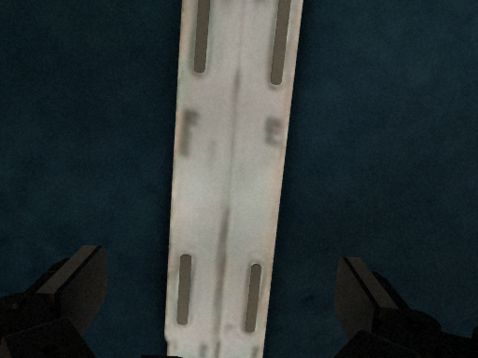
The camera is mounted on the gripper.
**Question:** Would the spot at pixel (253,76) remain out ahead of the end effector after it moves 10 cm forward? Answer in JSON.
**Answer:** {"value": false}

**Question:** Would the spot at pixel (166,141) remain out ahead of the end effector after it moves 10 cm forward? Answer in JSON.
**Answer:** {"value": false}

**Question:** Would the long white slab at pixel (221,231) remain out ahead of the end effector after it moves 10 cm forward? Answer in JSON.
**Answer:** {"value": false}

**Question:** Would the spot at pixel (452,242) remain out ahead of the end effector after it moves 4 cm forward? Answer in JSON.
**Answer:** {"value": true}

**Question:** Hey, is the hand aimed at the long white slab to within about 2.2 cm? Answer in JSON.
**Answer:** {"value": true}

